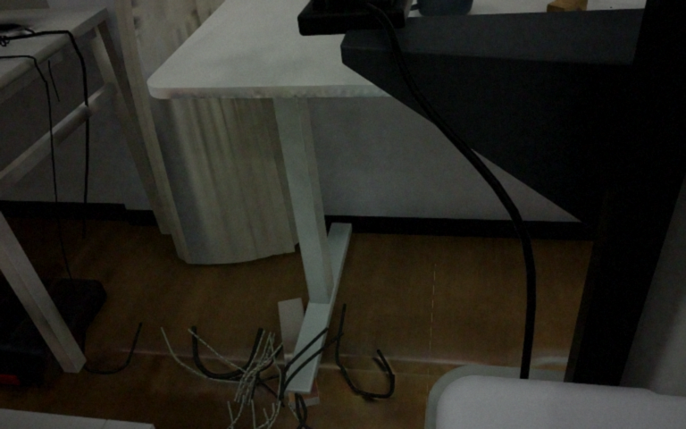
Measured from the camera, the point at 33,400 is 1.3 metres away.
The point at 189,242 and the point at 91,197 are 0.5 metres apart.
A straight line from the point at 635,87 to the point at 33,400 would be 1.4 metres long.
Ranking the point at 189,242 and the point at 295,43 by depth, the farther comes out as the point at 189,242.
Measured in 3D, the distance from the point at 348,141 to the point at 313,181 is 0.3 metres.
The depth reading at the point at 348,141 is 1.6 metres.
